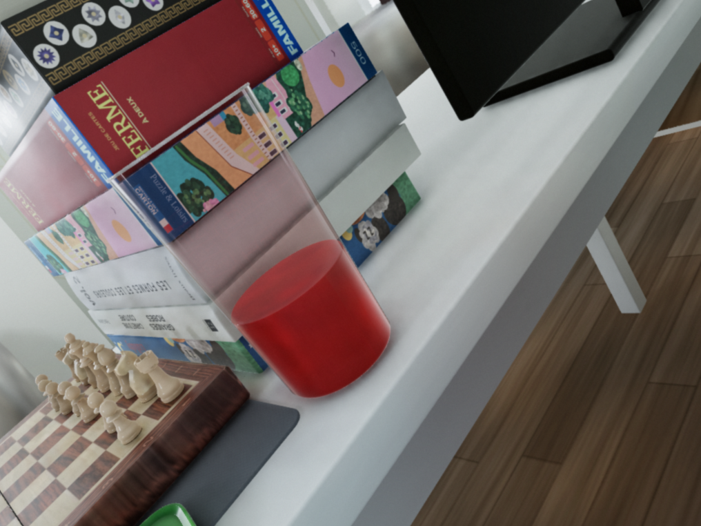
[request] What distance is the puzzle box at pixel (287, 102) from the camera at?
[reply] about 43.6cm
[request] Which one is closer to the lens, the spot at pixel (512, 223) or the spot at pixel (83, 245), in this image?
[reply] the spot at pixel (512, 223)
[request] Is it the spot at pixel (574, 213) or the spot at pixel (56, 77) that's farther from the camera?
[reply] the spot at pixel (574, 213)
